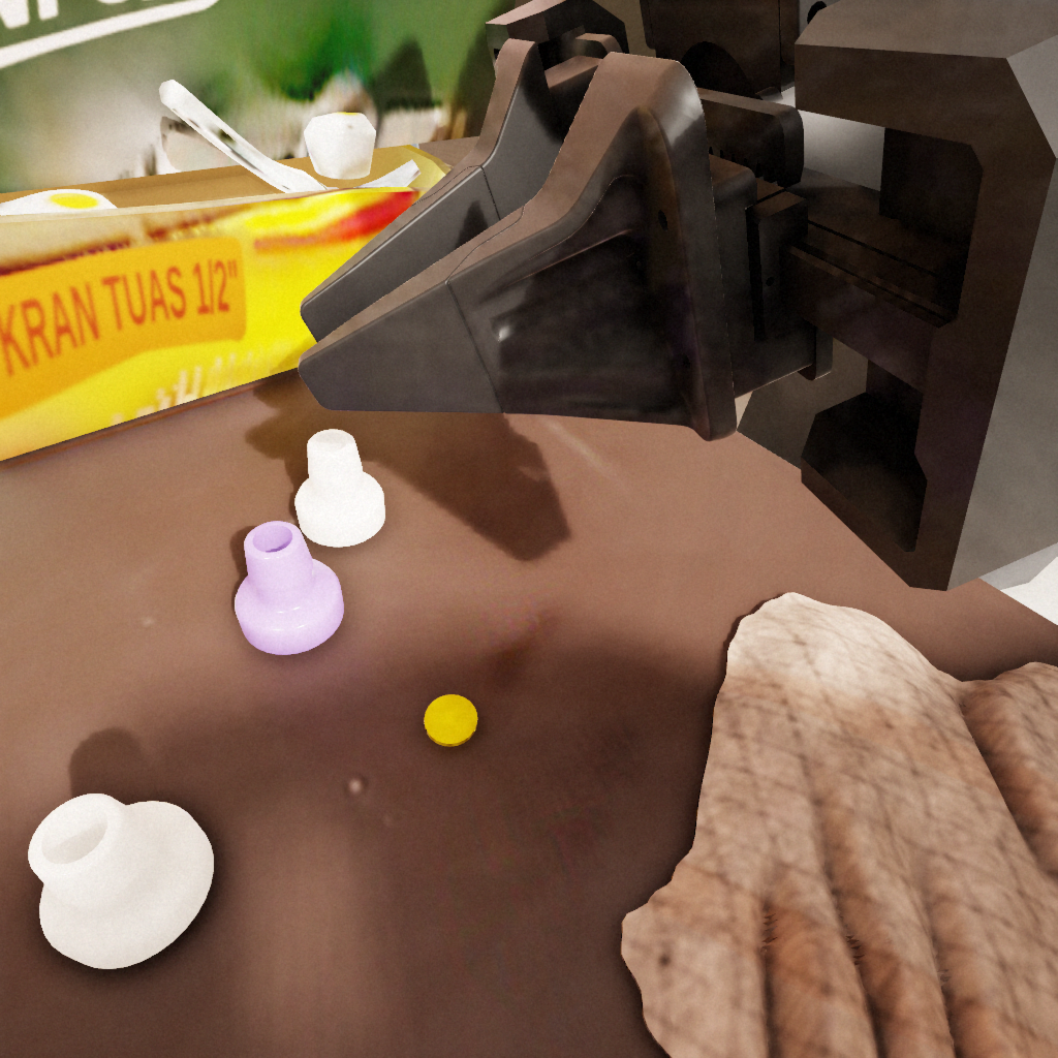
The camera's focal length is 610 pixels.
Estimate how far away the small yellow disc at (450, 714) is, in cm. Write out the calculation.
Physical size ≈ 1.2 cm
Endpoints: (450, 694), (450, 747)
Size in pixels = 747 - 694 = 53 px
Depth = focal length * physical size / size in pixels = 610 * 1.2 / 53 = 13.8 cm
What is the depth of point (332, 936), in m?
0.11
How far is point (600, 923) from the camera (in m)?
0.12
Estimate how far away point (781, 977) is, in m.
0.11
